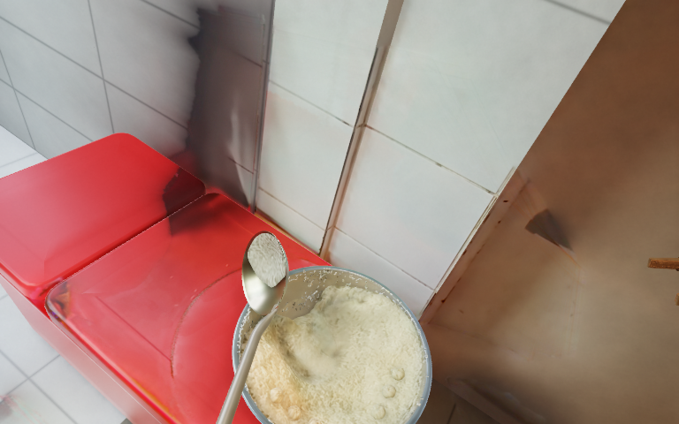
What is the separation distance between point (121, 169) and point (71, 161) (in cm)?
12.7

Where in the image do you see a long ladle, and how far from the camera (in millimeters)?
(263,298), 742 millimeters

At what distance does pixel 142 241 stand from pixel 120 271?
0.305ft

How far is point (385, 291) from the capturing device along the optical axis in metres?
0.842

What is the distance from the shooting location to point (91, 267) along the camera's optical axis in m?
0.875

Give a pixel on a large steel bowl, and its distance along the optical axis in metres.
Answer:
[295,306], 0.865 metres

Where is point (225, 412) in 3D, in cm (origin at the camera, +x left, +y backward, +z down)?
(15.3, -55.2, 27.1)

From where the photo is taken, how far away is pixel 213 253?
38.01 inches

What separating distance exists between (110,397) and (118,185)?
0.573 meters

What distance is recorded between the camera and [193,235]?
99.2cm

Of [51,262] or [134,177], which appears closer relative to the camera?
[51,262]

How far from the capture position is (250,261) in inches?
30.24

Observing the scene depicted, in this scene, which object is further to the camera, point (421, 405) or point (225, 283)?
point (225, 283)

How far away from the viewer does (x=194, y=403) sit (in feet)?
2.386

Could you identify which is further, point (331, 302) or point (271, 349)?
point (331, 302)

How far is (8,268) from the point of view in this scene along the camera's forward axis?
833mm

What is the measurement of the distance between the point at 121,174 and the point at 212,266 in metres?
0.392

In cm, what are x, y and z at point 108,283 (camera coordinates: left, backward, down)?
(48.1, -85.3, 15.0)

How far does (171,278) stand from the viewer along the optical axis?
894 mm
